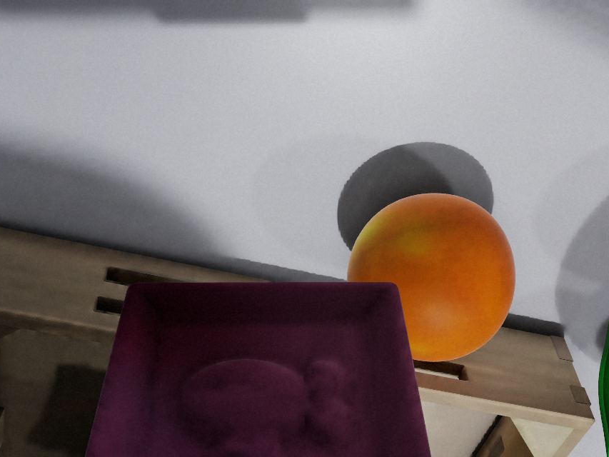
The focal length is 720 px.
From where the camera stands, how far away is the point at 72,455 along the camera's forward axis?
17.11 inches

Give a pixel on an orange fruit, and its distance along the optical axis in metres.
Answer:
[456, 268], 0.273 metres

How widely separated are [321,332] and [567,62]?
0.203m

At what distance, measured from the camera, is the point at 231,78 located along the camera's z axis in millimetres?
292

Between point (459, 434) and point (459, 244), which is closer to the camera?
point (459, 244)

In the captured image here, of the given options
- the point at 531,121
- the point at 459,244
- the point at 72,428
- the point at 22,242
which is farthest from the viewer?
the point at 72,428

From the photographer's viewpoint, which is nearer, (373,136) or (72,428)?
(373,136)

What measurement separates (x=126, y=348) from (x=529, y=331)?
29.4 cm

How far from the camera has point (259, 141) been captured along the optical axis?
1.016 ft

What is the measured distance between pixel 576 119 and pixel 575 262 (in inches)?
3.13

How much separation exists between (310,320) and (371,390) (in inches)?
0.79

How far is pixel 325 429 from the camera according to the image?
116mm

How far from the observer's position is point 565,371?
0.359 metres

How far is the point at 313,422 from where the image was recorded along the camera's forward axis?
0.117 metres

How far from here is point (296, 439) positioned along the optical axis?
0.116 meters

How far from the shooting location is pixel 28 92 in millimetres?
296

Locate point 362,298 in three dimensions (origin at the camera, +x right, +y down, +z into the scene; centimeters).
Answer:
(1.1, 1.4, 14.0)

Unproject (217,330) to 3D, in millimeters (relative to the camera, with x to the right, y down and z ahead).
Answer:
(-17, 19, 136)
